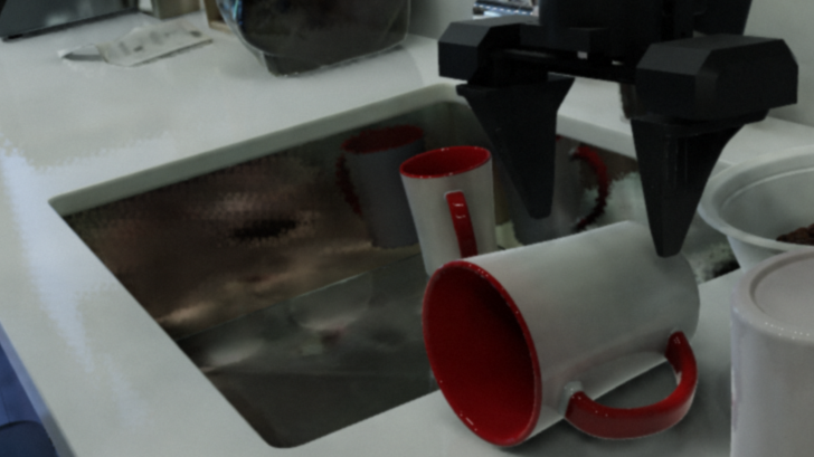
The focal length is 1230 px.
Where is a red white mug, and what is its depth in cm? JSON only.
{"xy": [536, 327], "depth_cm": 53.5}
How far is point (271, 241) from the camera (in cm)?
119.2
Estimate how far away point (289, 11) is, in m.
1.344
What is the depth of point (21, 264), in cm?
93.0
